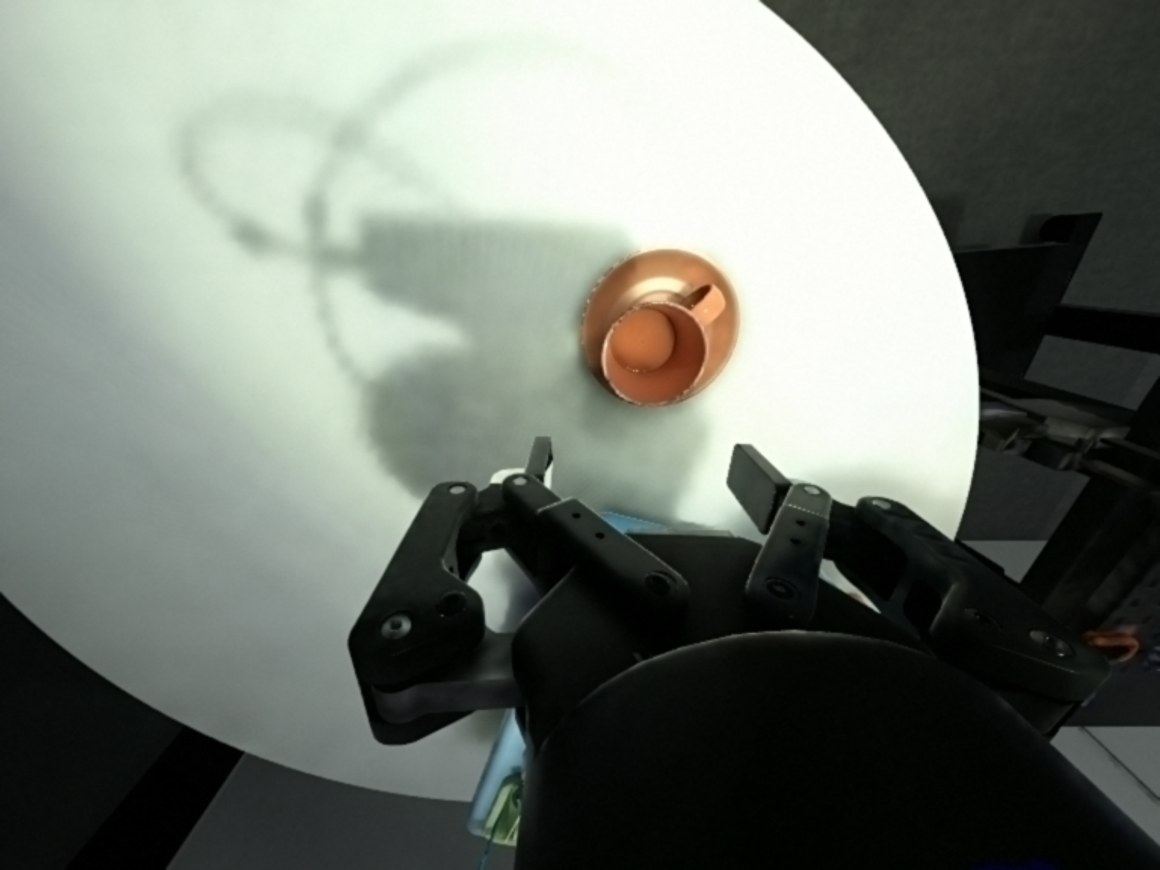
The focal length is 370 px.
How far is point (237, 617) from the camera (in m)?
0.373
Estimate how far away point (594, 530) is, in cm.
8.9
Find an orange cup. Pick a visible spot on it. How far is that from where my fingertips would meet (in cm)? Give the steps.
Where the fingertips would meet: at (639, 448), depth ≈ 17.4 cm
Orange cup: at (674, 360), depth ≈ 23.7 cm
Forward = object depth - fingertip depth = 23.7 - 17.4 = 6.3 cm
Right of the fingertips ≈ 3.3 cm
Down from the fingertips ≈ -5.5 cm
Distance = √(forward² + right² + down²) = √(6.3² + 3.3² + (-5.5)²) = 9.0 cm
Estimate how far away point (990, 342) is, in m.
1.101
